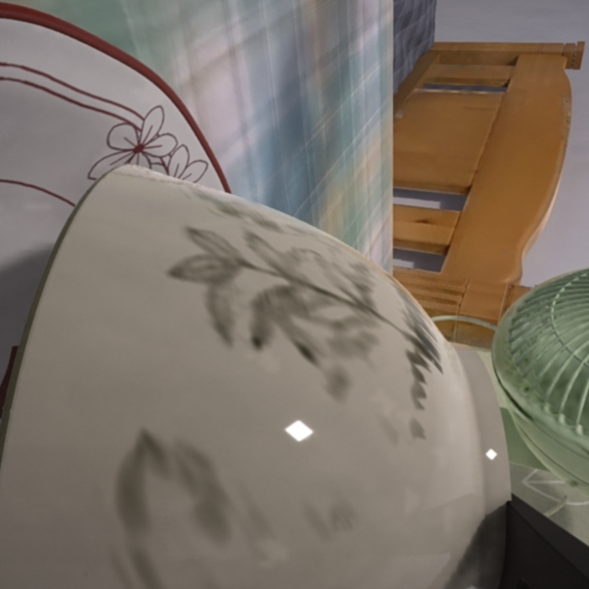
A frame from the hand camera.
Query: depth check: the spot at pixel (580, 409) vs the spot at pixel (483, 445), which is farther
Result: spot at pixel (580, 409)
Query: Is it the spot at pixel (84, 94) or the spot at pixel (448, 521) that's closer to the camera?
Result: spot at pixel (448, 521)
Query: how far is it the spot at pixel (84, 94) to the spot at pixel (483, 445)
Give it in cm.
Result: 10.9
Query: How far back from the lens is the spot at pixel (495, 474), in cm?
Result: 10.2
